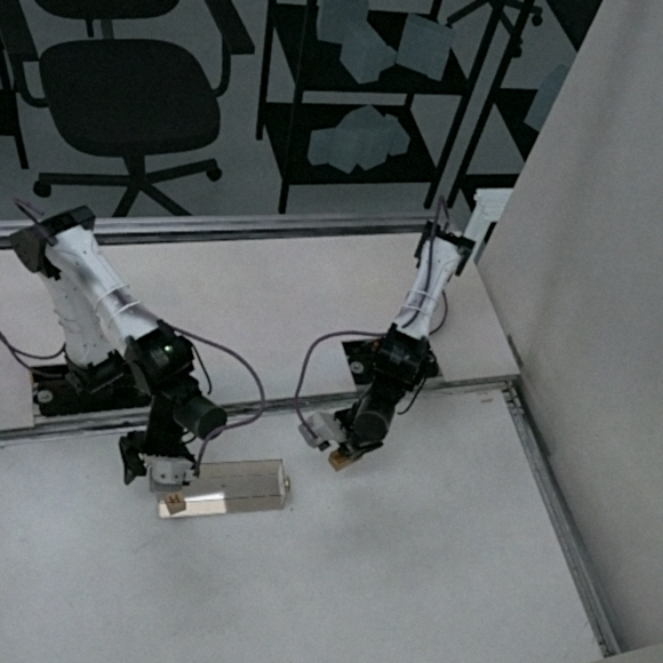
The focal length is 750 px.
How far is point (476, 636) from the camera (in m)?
1.388
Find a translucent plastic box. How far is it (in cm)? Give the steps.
Position in the image: (249, 477)
Edges: (221, 463), (225, 513)
Span in pixels = sqrt((225 - 221)^2 + (513 - 463)^2) = 50 px
Real span: about 9.1 cm
Depth = focal length * real span / span in pixels = 750 * 9.1 / 50 = 136.5 cm
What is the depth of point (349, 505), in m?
1.450
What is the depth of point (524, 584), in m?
1.466
